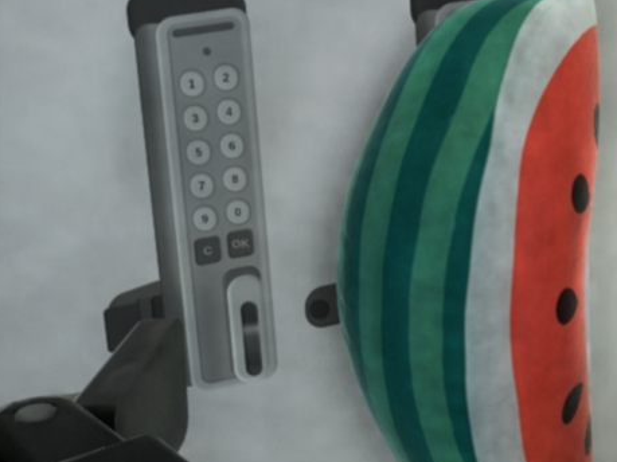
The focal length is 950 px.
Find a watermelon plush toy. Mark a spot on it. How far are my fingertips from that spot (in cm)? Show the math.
Where the fingertips would meet: at (431, 345), depth ≈ 17.8 cm
Watermelon plush toy: at (499, 165), depth ≈ 18.6 cm
Forward = object depth - fingertip depth = 18.6 - 17.8 = 0.8 cm
Right of the fingertips ≈ 1.3 cm
Down from the fingertips ≈ -3.4 cm
Straight-line distance = √(forward² + right² + down²) = √(0.8² + 1.3² + (-3.4)²) = 3.7 cm
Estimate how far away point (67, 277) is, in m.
0.218
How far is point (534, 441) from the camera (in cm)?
20.1
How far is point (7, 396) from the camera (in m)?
0.218
